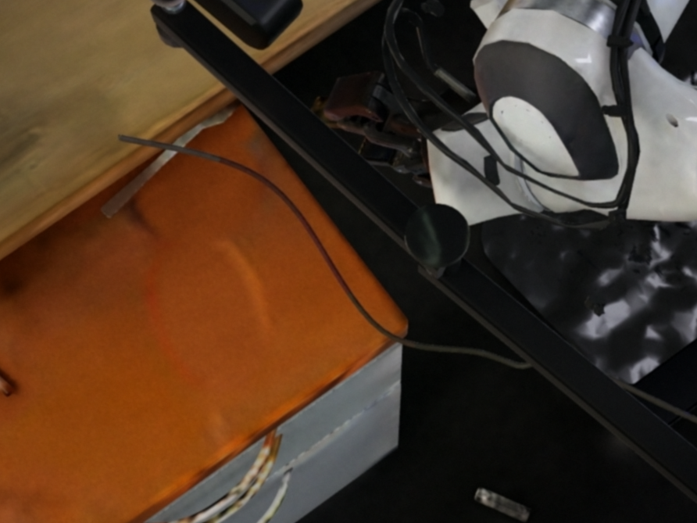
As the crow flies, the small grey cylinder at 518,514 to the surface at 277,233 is 24 in.
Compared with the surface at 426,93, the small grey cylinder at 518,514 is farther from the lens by 30 in.
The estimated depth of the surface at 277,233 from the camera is 46 in.
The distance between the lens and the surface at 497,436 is 66 in.
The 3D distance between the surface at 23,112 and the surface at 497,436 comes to 32 in.
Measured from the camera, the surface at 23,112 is 41 in away.
